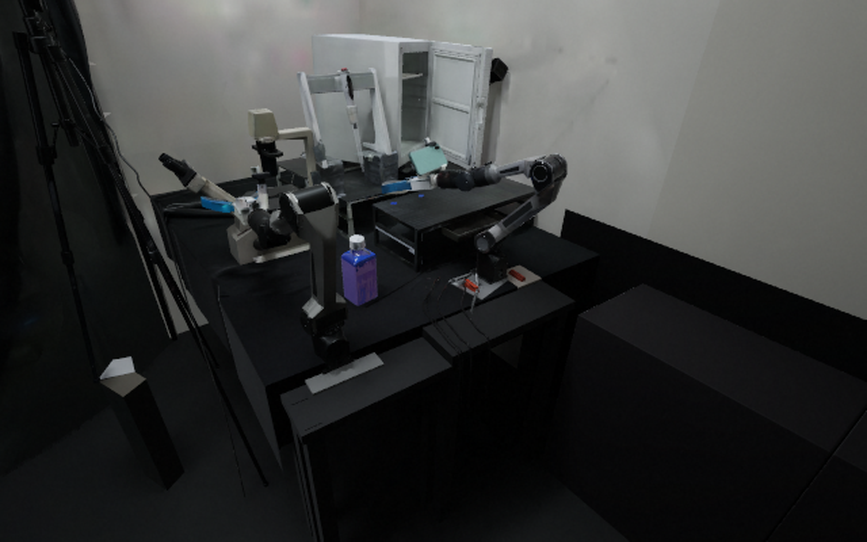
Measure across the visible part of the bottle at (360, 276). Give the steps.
Actual size ≈ 9.1 cm
Endpoints: (343, 277), (376, 276)
Size in pixels = √((376 − 343)² + (277 − 276)²) = 33 px
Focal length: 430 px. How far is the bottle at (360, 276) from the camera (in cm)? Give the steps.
Depth = focal length × actual size / size in pixels = 430 × 9.1 / 33 = 118.6 cm
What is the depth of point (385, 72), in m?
1.511
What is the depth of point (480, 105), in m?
1.592
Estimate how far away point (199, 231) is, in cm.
159.1
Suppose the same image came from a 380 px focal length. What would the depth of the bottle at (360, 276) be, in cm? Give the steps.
Depth = focal length × actual size / size in pixels = 380 × 9.1 / 33 = 104.8 cm
